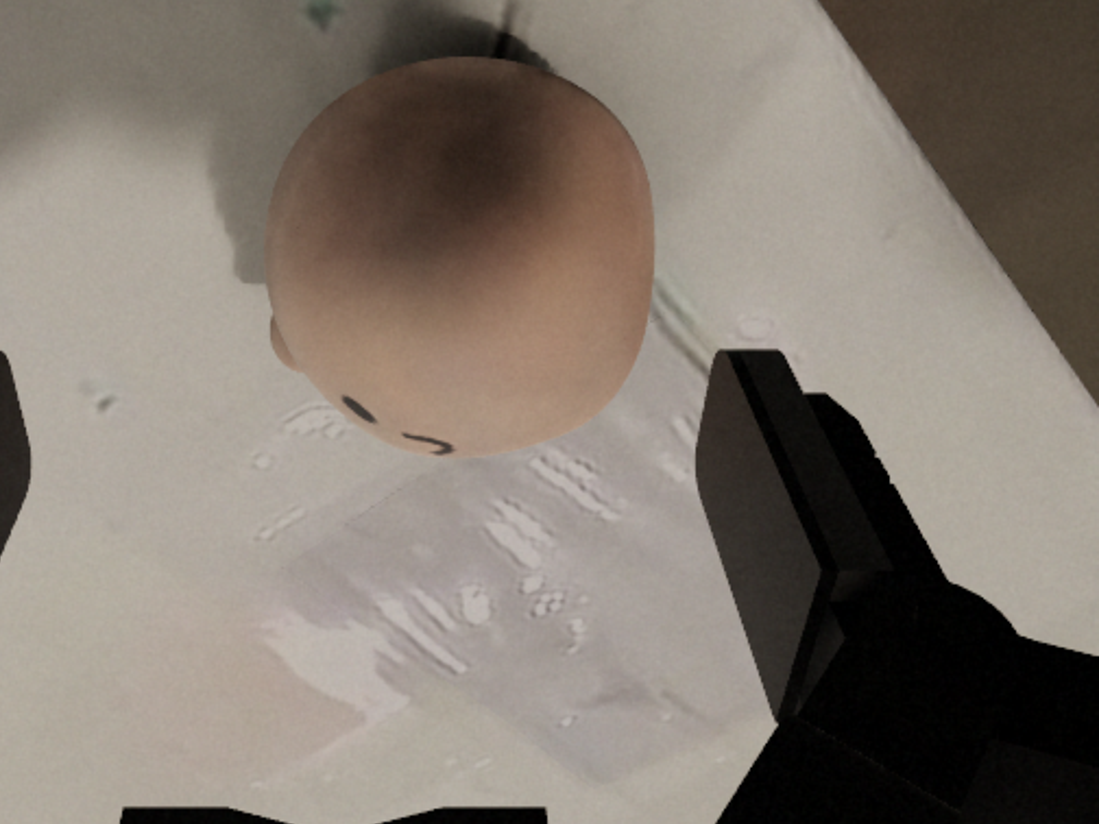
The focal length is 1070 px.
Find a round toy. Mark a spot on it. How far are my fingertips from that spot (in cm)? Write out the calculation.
Where the fingertips would meet: at (363, 378), depth ≈ 13.9 cm
Round toy: at (487, 197), depth ≈ 20.5 cm
Ahead = object depth − fingertip depth = 20.5 − 13.9 = 6.6 cm
Right of the fingertips ≈ 2.1 cm
Down from the fingertips ≈ -2.9 cm
Straight-line distance = √(ahead² + right² + down²) = √(6.6² + 2.1² + (-2.9)²) = 7.5 cm
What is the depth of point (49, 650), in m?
0.380
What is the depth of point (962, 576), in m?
0.360
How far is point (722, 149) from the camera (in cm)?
27.6
